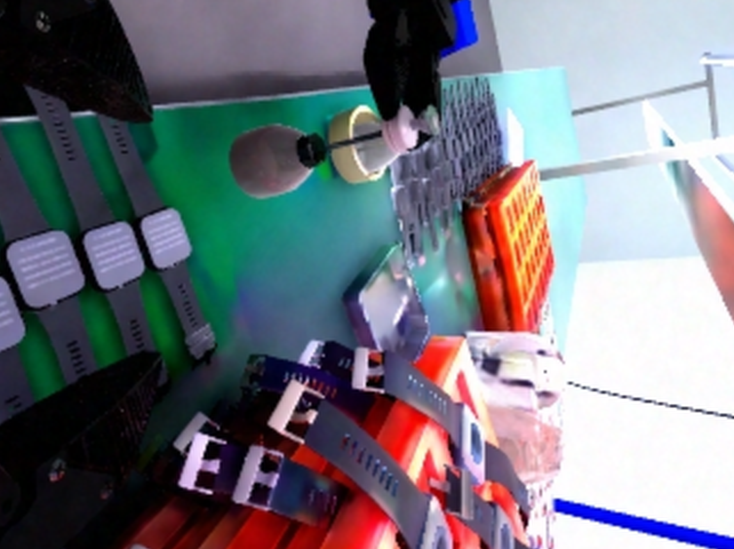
Relative to the TCP, is the watch at <33, 282> off to the right? Return a boolean.
false
How much reach is still needed along the approach axis to get level with the bottle at <273, 161>? Give it in inches. Roughly is fine.
7
Looking at the image, is the point at <58, 101> situated on the gripper's left or right?
left
Measure the sideways offset of the point at <28, 291> from the jaws. Give it in inches. Roughly is fine.
left 4
